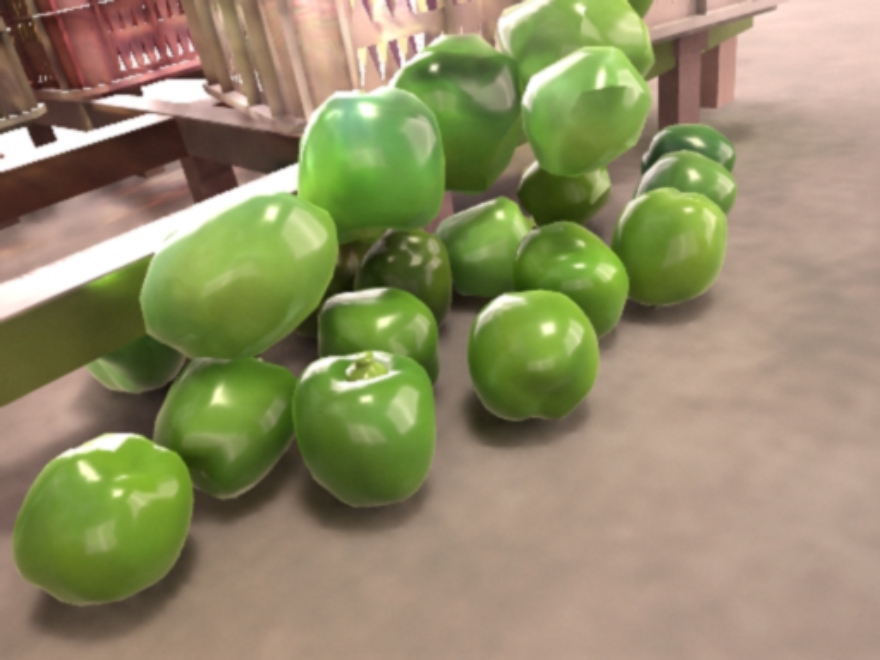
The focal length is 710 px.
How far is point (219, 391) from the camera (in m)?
0.349
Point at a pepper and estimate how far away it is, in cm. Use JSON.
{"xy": [246, 279], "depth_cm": 32.7}
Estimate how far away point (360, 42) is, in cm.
50.4
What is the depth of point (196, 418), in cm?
34.2
